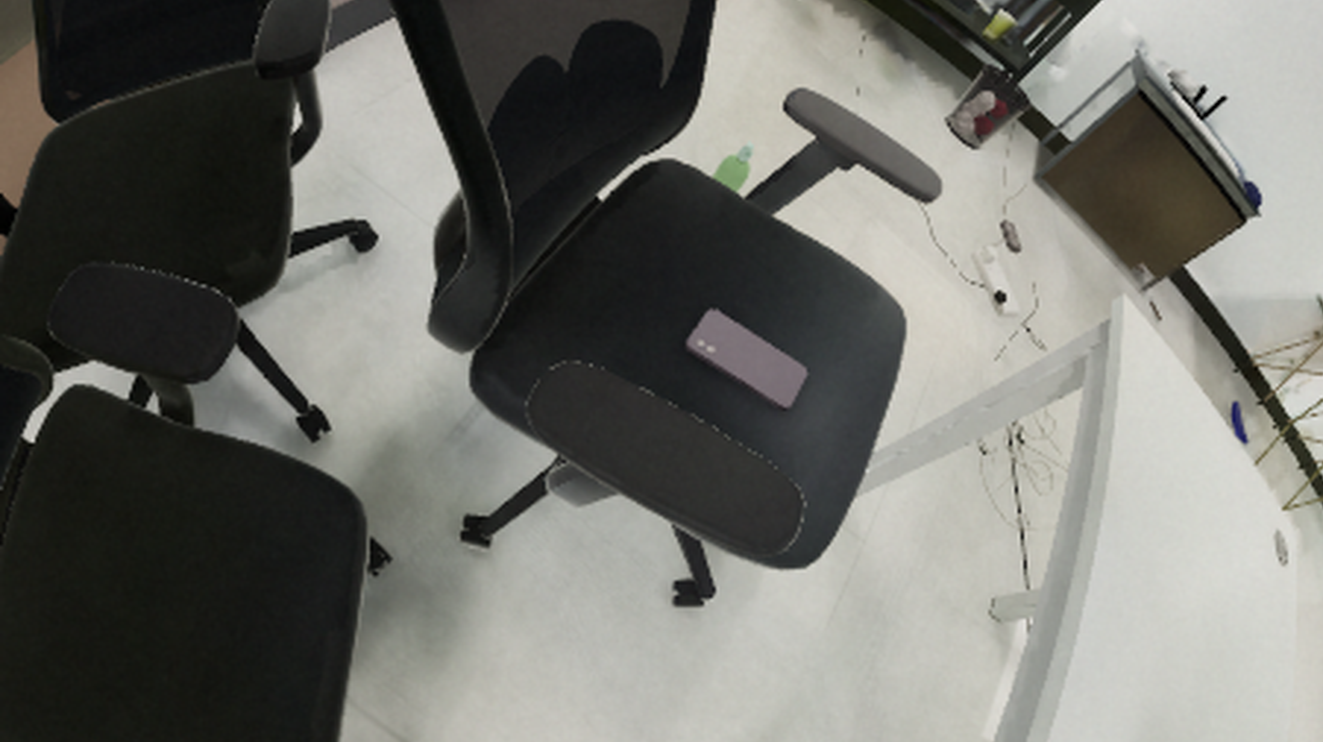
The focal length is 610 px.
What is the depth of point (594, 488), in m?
0.570
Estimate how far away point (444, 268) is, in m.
0.621
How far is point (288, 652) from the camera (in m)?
0.413
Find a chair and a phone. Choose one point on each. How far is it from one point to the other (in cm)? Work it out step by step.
Chair: pixel (121, 696), depth ≈ 31.4 cm
Phone: pixel (770, 371), depth ≈ 73.8 cm
Offset in the image plane ≈ 70.3 cm
Depth offset = 73.8 − 31.4 = 42.4 cm
Total distance = √(offset in the image plane² + depth offset²) = √(70.3² + 42.4²) = 82.1 cm
